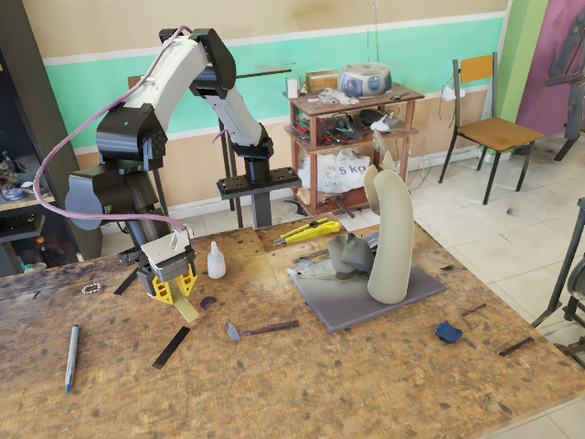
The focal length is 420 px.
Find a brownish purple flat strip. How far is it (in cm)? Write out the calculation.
Location: (280, 326)
Edges: (240, 333), (298, 323)
Span in pixels = √((298 − 240)² + (333 − 323)²) = 59 px
Actual span ≈ 9.1 cm
Distance = focal length × actual span / span in pixels = 420 × 9.1 / 59 = 64.8 cm
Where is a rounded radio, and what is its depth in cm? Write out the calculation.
Location: (352, 83)
Edges: (338, 77), (393, 77)
Span in pixels = 393 − 338 = 55 px
Actual span ≈ 29.0 cm
Distance = focal length × actual span / span in pixels = 420 × 29.0 / 55 = 221.5 cm
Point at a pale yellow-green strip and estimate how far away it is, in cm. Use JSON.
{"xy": [182, 300], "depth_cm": 64.5}
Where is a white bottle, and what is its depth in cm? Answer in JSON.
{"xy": [213, 263], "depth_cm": 75.1}
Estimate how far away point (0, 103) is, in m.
1.915
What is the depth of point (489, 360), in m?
0.582
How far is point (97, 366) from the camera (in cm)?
61.1
